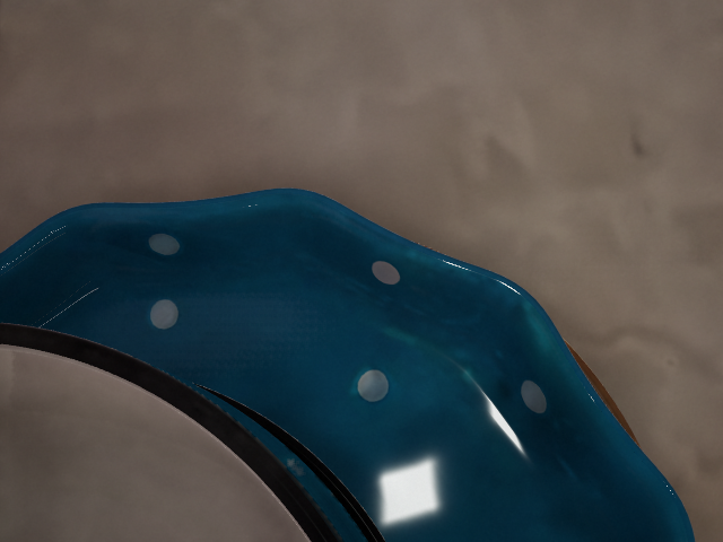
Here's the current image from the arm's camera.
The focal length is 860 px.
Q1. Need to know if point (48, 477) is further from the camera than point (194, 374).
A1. no

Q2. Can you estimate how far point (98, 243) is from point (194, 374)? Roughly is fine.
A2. Close to 0.04 m.

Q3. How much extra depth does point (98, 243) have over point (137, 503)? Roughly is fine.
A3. 0.05 m farther.

